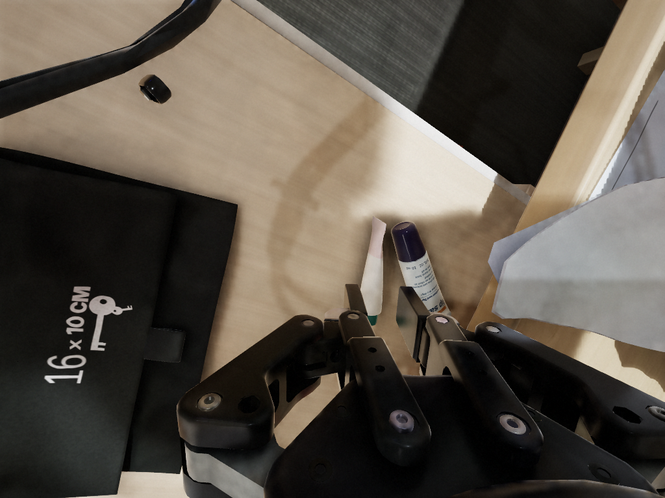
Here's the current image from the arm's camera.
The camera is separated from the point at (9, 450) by 14 centimeters.
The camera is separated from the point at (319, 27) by 79 centimeters.
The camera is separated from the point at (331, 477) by 6 centimeters.
